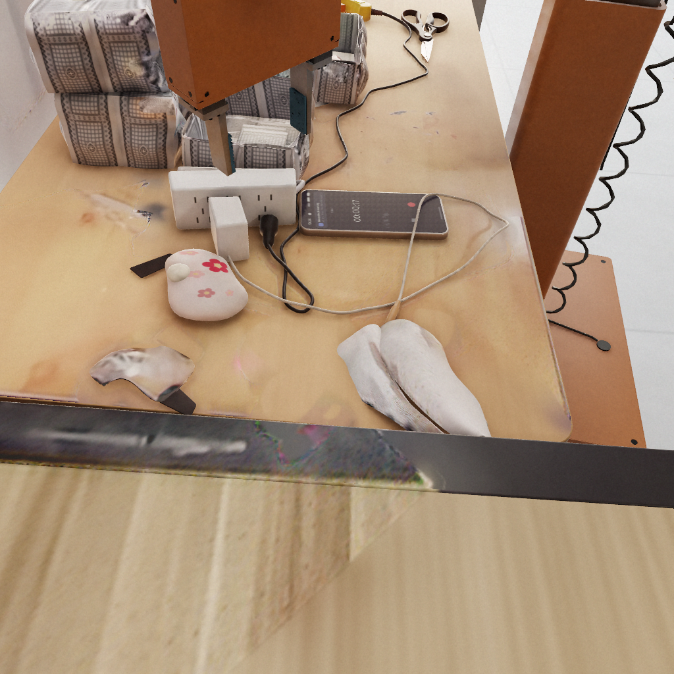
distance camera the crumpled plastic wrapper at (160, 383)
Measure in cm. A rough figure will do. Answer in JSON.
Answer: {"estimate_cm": 52}
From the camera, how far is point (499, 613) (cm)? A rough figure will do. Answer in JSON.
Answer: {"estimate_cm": 39}
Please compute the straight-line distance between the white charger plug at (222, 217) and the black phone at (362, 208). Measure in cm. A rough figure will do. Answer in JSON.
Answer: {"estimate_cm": 17}
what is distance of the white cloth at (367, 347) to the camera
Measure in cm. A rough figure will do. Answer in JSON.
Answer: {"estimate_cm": 56}
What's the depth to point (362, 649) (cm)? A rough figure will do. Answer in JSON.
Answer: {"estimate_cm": 37}
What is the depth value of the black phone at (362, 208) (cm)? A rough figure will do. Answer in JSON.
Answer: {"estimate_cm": 70}
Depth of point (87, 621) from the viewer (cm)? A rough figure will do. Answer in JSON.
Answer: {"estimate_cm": 37}
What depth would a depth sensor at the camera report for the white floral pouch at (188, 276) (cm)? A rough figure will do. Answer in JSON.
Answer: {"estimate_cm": 58}
